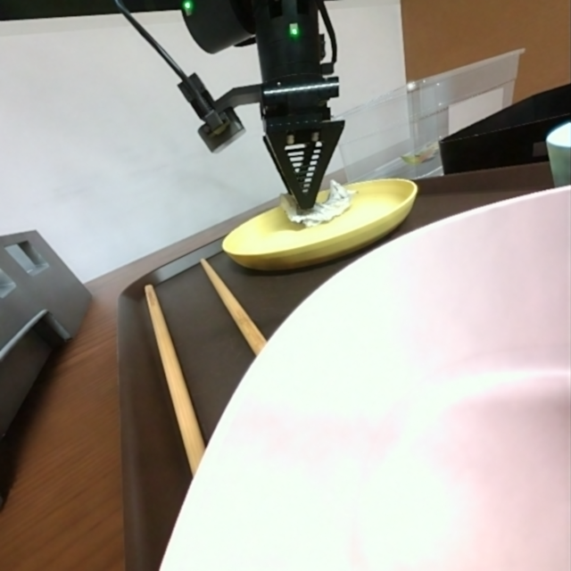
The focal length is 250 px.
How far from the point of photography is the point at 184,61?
466mm

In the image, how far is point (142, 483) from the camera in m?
0.069

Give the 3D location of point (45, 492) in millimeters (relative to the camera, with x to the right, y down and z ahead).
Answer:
(-94, 82, 98)

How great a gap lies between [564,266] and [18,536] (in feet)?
0.609

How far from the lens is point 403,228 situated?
7.79 inches

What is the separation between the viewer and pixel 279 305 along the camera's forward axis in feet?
0.508

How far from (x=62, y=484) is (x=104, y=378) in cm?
6.5

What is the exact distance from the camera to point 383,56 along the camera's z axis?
28.35 inches

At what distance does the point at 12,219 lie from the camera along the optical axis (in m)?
0.391

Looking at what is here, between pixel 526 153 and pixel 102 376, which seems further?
pixel 526 153

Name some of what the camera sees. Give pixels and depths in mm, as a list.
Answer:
- yellow plate (392, 205): 244 mm
- wooden chopstick (177, 385): 110 mm
- crumpled tissue (325, 211): 268 mm

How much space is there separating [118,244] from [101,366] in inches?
15.07

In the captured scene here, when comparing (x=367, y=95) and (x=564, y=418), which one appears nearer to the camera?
(x=564, y=418)

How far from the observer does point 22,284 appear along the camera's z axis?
20.7 centimetres

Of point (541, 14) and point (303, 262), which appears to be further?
point (541, 14)

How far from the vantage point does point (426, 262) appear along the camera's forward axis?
63 mm

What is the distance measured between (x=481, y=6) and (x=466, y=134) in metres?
0.639

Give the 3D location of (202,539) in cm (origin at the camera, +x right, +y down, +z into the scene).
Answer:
(-0.9, 2.7, 2.6)
